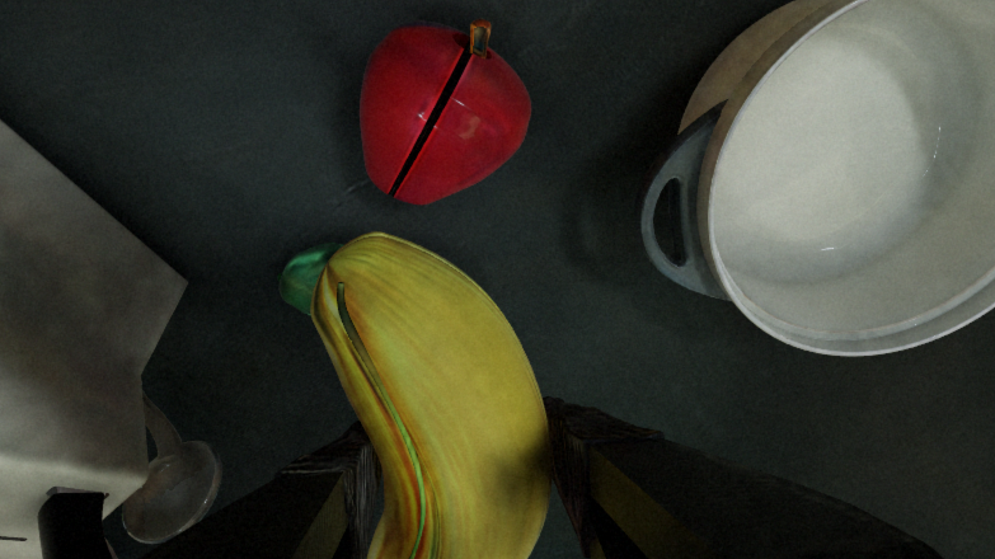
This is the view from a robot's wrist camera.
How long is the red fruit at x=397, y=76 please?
The longest visible dimension of the red fruit at x=397, y=76 is 1.8 in.

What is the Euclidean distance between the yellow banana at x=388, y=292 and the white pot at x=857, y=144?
The actual distance between the yellow banana at x=388, y=292 and the white pot at x=857, y=144 is close to 8.9 in.

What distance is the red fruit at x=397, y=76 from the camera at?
From the viewpoint of this photo, the red fruit at x=397, y=76 is 8.1 in away.

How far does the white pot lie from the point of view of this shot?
Seen from the camera, the white pot lies at a depth of 10.4 in.

